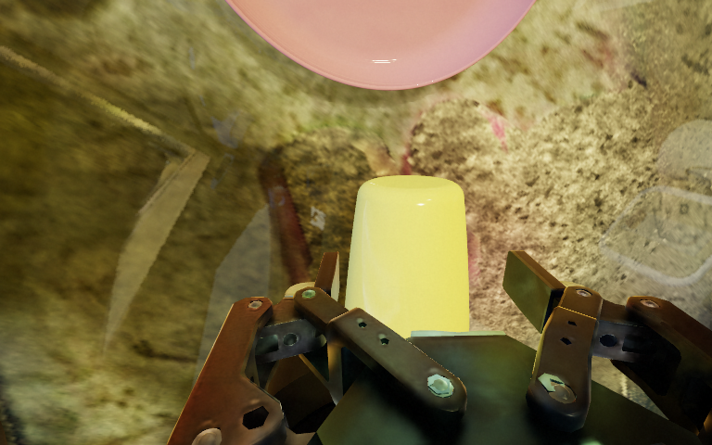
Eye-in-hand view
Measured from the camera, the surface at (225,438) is 6 centimeters away.
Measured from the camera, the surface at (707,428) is 7 centimeters away.
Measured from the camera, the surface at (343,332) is 9 centimeters away.
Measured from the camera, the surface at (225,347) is 9 centimeters away.
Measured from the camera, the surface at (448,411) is 6 centimeters away.
